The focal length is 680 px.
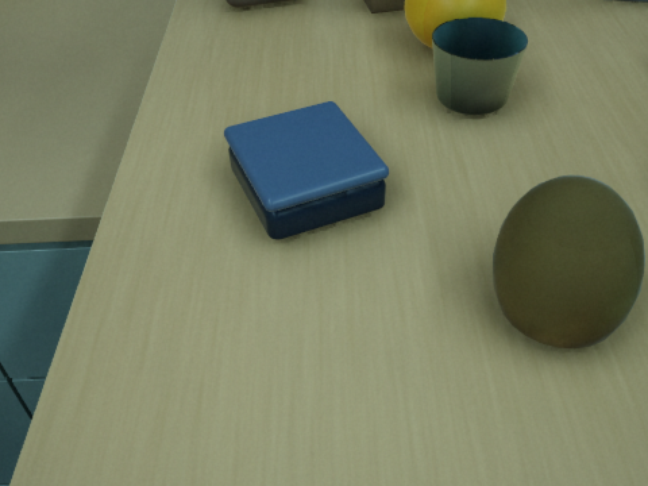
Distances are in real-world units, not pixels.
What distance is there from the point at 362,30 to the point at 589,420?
0.293 meters

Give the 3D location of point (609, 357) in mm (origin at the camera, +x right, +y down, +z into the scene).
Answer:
(103, 41, 241)

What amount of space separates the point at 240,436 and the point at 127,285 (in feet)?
0.286

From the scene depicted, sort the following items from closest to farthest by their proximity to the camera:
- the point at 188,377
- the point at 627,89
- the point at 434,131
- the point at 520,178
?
the point at 188,377
the point at 520,178
the point at 434,131
the point at 627,89

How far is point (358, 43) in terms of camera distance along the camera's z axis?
41.9 centimetres

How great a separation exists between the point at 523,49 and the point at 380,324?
0.167 m

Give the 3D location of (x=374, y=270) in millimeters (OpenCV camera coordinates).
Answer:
(21, 11, 277)

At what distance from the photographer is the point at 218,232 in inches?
11.70

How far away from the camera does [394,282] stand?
271 mm

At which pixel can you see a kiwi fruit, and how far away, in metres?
(556, 257), 0.218 metres

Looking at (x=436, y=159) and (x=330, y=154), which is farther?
(x=436, y=159)

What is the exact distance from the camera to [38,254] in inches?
21.47

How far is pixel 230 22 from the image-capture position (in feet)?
1.465

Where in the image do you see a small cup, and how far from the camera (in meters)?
[467,64], 0.329 meters

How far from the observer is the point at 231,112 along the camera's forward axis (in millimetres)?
367

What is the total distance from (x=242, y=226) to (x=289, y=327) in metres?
0.063

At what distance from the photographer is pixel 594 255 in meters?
0.215

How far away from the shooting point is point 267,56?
0.412 metres

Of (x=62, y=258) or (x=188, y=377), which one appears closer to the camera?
(x=188, y=377)
